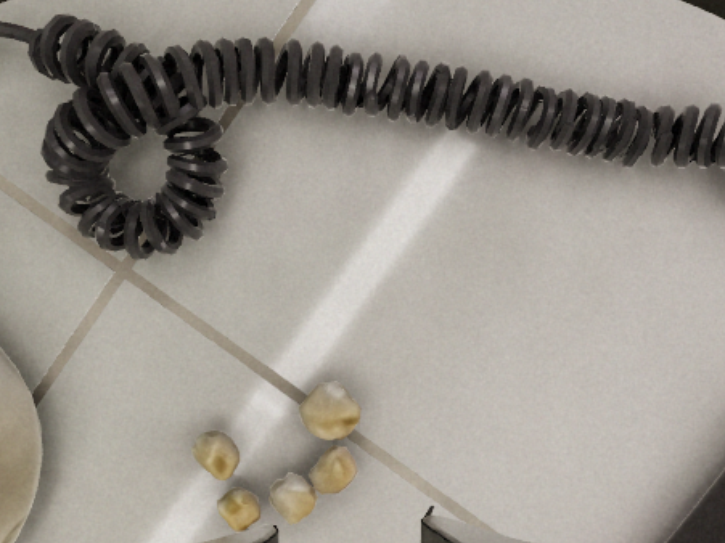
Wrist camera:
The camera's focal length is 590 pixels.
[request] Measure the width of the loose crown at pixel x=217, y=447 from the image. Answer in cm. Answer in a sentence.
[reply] The true width of the loose crown at pixel x=217, y=447 is 1.4 centimetres.
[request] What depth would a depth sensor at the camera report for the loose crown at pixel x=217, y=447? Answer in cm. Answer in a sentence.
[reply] In camera coordinates, the loose crown at pixel x=217, y=447 has a depth of 16.2 centimetres.
